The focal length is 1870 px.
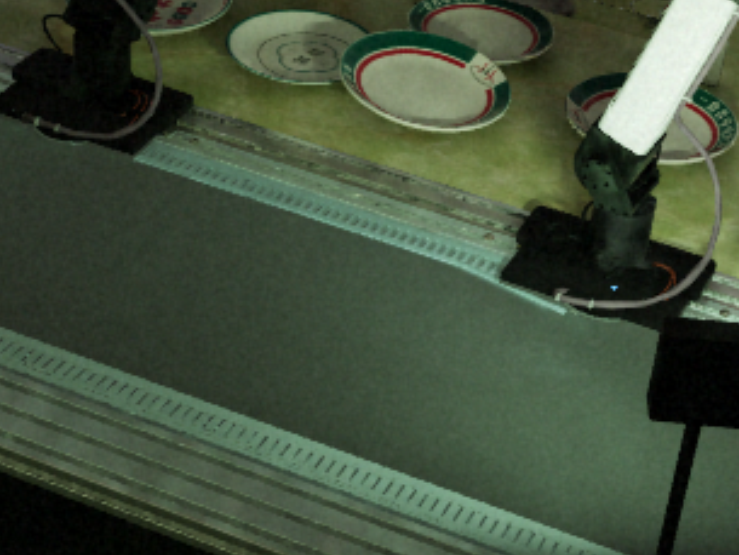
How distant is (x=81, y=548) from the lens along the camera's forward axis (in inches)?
103.22

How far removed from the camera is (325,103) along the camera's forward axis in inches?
83.87

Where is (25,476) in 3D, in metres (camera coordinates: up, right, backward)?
(-0.171, -0.295, -1.612)

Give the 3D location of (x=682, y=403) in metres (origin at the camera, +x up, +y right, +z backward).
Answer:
(-0.092, 0.229, -1.356)

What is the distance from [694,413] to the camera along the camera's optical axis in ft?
4.46

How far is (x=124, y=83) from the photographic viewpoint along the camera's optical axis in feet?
6.79

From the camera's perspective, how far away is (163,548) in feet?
8.64

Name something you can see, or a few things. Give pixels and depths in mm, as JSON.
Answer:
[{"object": "white plate", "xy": [454, 90], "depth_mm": 2156}]

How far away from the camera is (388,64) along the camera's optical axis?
217.4 cm

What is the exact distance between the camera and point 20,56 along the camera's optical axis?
2.17m

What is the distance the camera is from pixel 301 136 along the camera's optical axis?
206.4cm
